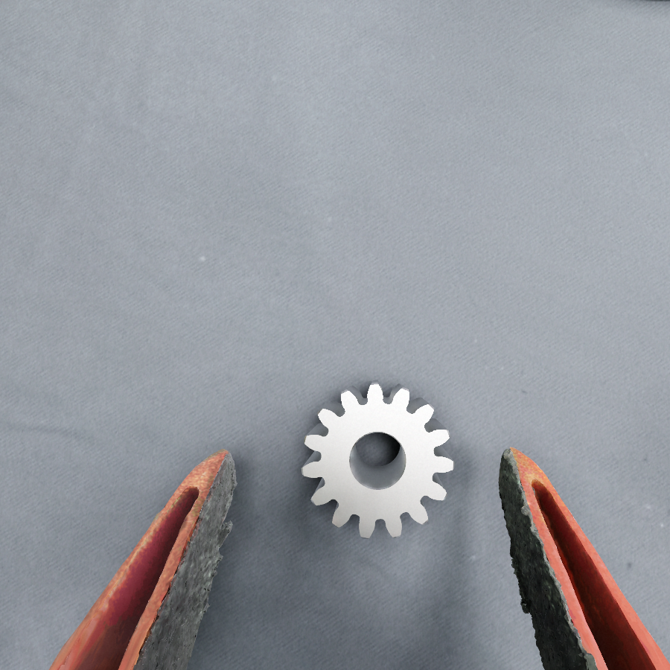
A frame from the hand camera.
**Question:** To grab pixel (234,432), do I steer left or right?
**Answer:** left

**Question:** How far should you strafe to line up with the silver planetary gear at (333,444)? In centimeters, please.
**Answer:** left: 0.9 cm

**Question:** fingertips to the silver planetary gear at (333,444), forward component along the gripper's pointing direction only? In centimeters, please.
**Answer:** 0.8 cm

